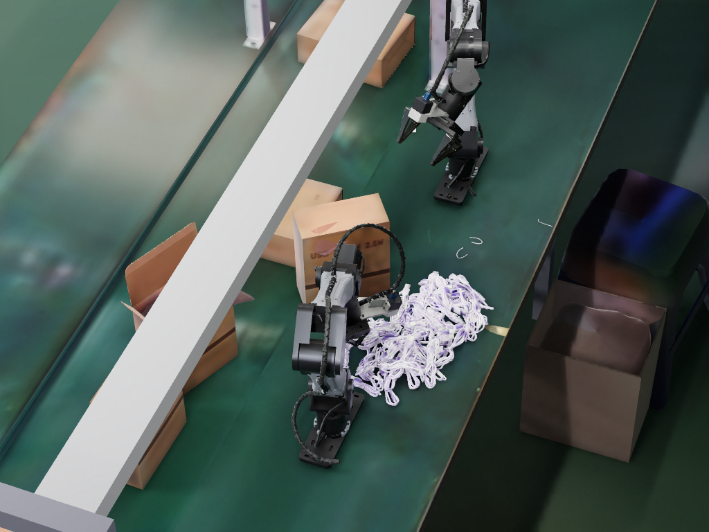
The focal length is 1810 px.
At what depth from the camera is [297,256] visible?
153.11 inches

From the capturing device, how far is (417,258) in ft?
13.253

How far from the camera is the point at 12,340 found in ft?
12.783

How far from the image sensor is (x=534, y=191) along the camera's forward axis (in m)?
4.179

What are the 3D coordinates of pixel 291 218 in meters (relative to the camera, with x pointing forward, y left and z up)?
(4.013, 0.140, 0.105)

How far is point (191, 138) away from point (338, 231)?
2.283 ft

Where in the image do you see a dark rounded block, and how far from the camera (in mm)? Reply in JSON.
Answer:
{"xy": [624, 229], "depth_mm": 4553}

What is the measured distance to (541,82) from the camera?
4441mm

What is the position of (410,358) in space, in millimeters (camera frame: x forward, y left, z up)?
(3776, -116, -192)

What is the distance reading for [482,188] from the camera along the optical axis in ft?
13.747

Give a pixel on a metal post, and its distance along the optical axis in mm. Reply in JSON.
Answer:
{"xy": [255, 24], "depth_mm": 4541}

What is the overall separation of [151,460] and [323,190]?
2.603 feet

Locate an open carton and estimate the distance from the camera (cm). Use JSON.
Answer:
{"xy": [607, 347], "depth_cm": 442.2}

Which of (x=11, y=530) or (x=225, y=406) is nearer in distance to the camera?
(x=11, y=530)

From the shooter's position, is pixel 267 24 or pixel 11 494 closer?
pixel 11 494

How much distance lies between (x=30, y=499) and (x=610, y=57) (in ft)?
8.959

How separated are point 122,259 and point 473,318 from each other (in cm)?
80.6

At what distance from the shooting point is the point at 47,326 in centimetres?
392.2

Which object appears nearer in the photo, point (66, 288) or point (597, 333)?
point (66, 288)

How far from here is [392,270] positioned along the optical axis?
13.176 feet
